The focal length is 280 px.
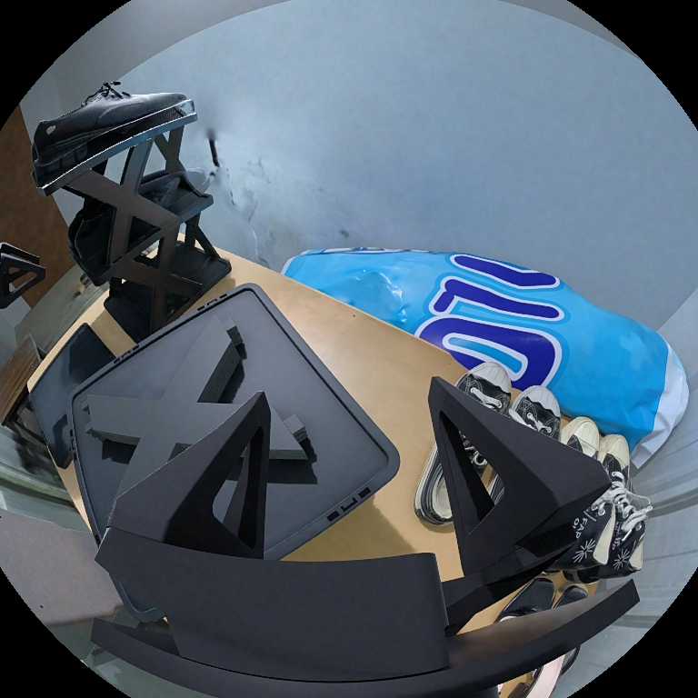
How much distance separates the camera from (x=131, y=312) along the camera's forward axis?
485 mm

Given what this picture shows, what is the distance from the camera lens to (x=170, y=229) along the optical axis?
38.1 cm

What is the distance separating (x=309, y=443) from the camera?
0.663ft

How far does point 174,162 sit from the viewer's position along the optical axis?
0.402 metres

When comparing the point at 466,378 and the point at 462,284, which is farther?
the point at 462,284

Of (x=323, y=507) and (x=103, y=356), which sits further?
(x=103, y=356)

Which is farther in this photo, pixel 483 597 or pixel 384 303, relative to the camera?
pixel 384 303

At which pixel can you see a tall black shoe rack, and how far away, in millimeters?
[179, 266], 565 millimeters

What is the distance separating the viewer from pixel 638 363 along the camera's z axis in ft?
1.037

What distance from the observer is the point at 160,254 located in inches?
15.27

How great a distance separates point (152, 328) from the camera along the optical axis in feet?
1.439

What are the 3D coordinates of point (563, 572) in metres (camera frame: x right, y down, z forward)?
(0.326, 0.338, 0.244)

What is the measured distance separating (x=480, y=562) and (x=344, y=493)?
13.0cm

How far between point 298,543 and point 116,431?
0.163 meters

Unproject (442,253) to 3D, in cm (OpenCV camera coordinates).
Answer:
(22.9, -23.5, 64.4)

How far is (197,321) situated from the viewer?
26.4 cm

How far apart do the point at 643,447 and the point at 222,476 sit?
0.656 metres

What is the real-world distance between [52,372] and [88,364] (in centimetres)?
14.1
